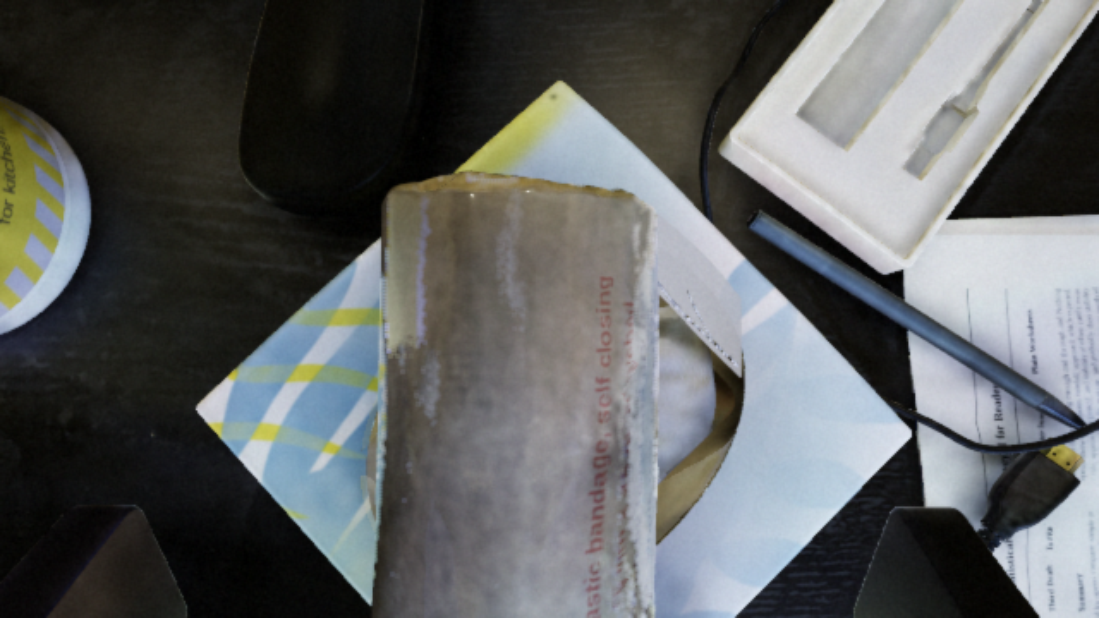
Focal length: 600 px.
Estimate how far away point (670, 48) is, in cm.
27.3
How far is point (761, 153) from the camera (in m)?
0.253
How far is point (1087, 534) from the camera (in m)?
0.252
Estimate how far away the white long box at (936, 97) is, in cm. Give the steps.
True size ≈ 9.2 cm
Edges: (823, 13), (999, 144)
Size in the image = sqrt((999 - 823)^2 + (144 - 13)^2) = 219 px
Depth = focal length * true size / size in the image = 600 * 9.2 / 219 = 25.2 cm
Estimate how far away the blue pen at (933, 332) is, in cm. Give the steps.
True size ≈ 16.1 cm
Edges: (750, 217), (1083, 427)
Size in the image = sqrt((1083 - 750)^2 + (427 - 217)^2) = 394 px
Depth = focal length * true size / size in the image = 600 * 16.1 / 394 = 24.5 cm
